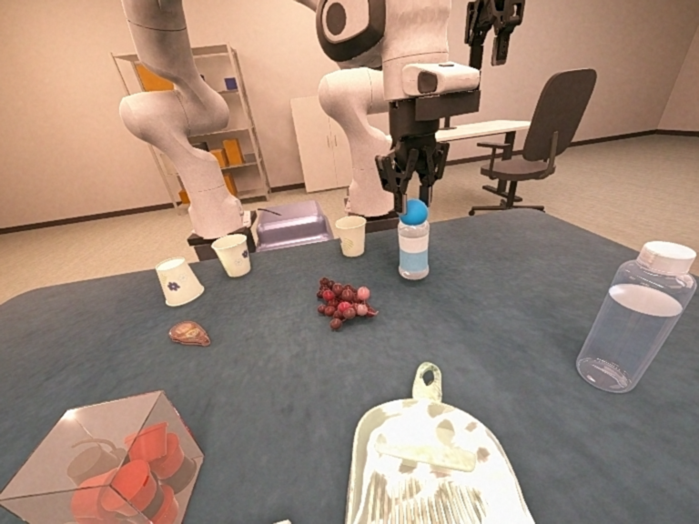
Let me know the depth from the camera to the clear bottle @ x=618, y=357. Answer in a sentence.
Measured from the camera, the clear bottle @ x=618, y=357 is 0.302 m away.
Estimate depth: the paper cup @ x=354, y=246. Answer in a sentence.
In this image, the depth of the paper cup @ x=354, y=246 is roughly 0.666 m.
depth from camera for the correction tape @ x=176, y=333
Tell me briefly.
The correction tape @ x=176, y=333 sits 0.481 m from the camera.
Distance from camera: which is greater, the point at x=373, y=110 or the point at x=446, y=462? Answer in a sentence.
Of the point at x=373, y=110 and the point at x=446, y=462, the one with the larger depth is the point at x=373, y=110.
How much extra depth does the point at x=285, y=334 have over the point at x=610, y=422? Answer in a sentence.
Depth-wise, the point at x=285, y=334 exceeds the point at x=610, y=422 by 0.172 m.
